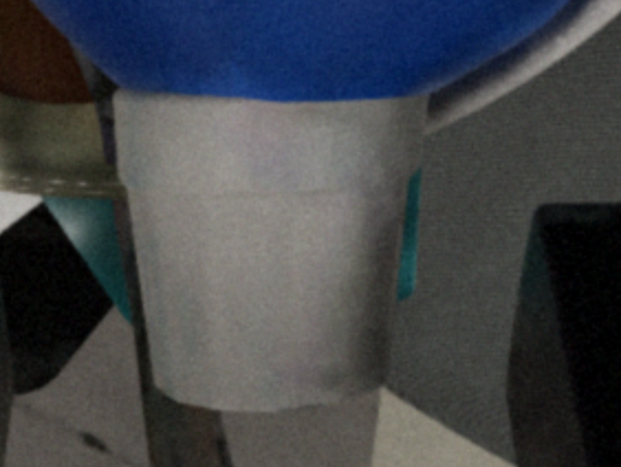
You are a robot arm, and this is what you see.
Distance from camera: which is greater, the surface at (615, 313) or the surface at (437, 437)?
the surface at (437, 437)
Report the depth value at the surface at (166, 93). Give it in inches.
4.5 inches
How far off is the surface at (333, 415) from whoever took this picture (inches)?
39.3 inches
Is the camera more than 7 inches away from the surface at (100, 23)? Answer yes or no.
no
